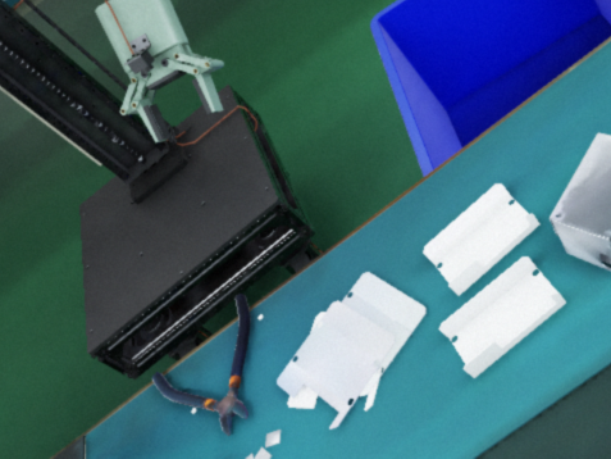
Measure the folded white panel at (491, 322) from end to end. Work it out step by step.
Real size ≈ 9.9 cm
Endpoints: (457, 351), (546, 278)
Apparent size = √((546 - 457)² + (351 - 278)²) = 115 px
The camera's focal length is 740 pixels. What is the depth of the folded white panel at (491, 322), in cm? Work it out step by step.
Distance from the camera = focal length × real size / apparent size = 740 × 9.9 / 115 = 63.7 cm
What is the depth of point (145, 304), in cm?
159.4
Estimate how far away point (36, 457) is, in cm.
204.8
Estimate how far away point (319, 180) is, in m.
2.162
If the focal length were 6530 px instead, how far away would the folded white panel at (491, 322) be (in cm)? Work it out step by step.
Distance from the camera = focal length × real size / apparent size = 6530 × 9.9 / 115 = 562.1 cm
